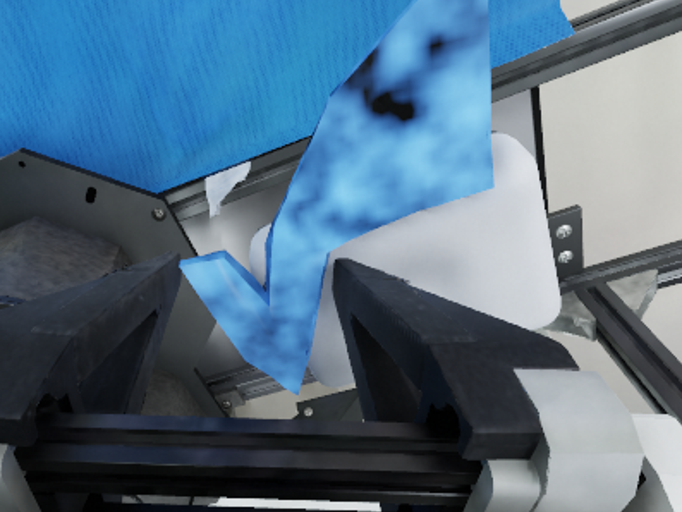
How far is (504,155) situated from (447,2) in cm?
4.8

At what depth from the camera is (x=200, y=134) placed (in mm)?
289

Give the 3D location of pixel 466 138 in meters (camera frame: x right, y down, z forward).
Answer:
(0.031, -0.030, 0.144)

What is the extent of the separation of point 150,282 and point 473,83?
0.314 feet

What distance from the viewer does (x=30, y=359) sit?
7.8cm

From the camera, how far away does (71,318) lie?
92 millimetres

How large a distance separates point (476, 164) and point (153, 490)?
11.5cm

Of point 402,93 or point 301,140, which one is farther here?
point 301,140

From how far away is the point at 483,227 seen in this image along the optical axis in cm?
16.2

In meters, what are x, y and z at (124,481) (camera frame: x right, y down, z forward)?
(-0.038, 0.039, 0.080)

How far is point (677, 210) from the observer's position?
1.30 metres

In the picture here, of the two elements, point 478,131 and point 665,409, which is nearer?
point 478,131

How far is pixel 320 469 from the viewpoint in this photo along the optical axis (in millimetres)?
82

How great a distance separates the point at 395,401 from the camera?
13.1cm

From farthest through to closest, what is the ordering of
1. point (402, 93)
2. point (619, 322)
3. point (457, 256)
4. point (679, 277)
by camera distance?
point (679, 277) → point (619, 322) → point (457, 256) → point (402, 93)

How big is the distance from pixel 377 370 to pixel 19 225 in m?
0.25

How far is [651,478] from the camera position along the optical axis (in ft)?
0.29

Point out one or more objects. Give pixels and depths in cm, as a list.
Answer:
- case (358, 176): 14.5 cm
